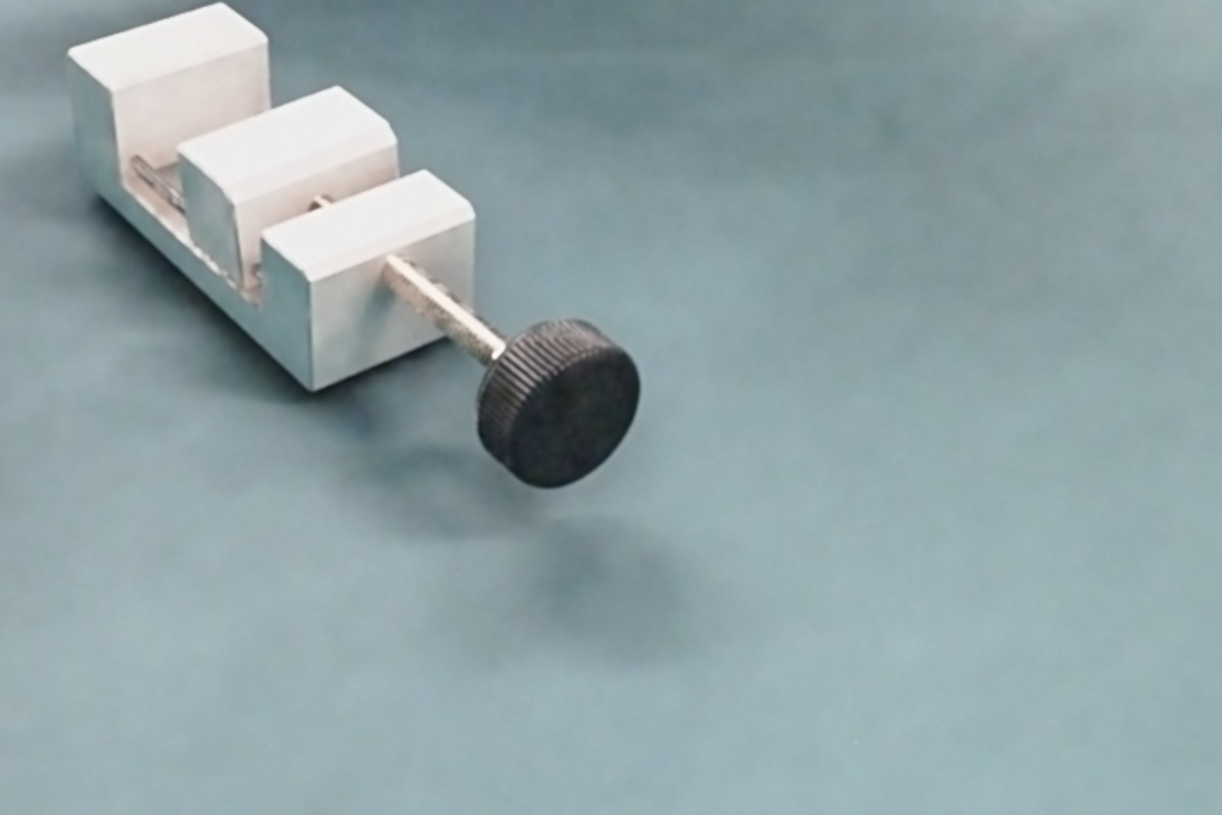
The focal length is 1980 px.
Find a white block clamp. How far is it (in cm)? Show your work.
Pixel: (224, 168)
Edges: (258, 341), (414, 174)
Size in the image = √((414 − 258)² + (341 − 174)²) = 229 px
Physical size ≈ 2.9 cm
Depth = focal length × physical size ÷ size in the image = 1980 × 2.9 ÷ 229 = 25.1 cm
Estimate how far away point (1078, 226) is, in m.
0.28
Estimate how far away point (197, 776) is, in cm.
20.0
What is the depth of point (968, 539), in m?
0.23
